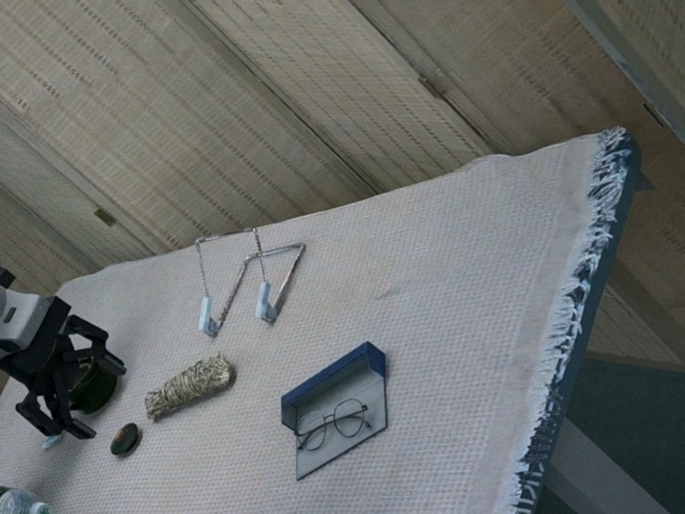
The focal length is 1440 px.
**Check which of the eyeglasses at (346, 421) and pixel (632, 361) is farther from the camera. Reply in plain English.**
Of the two, the eyeglasses at (346, 421) and pixel (632, 361), the farther is pixel (632, 361).

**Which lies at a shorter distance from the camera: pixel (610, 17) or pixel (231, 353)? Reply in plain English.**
In this photo, of pixel (610, 17) and pixel (231, 353), the one closer to the camera is pixel (610, 17).

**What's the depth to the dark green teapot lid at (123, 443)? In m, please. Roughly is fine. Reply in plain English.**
Measured from the camera, the dark green teapot lid at (123, 443) is 2.3 m away.

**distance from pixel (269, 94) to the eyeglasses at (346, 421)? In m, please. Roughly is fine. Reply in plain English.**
The 3D distance between pixel (269, 94) and the eyeglasses at (346, 421) comes to 0.8 m.

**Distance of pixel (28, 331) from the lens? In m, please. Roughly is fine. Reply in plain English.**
The distance from the camera to pixel (28, 331) is 1.6 m.

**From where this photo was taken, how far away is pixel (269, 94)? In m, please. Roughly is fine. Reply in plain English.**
From the viewpoint of this photo, pixel (269, 94) is 2.5 m away.

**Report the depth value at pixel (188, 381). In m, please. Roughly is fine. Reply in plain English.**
The distance between the camera and pixel (188, 381) comes out to 2.3 m.

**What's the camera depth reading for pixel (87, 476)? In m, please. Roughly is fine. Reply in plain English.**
From the look of it, pixel (87, 476) is 2.4 m from the camera.

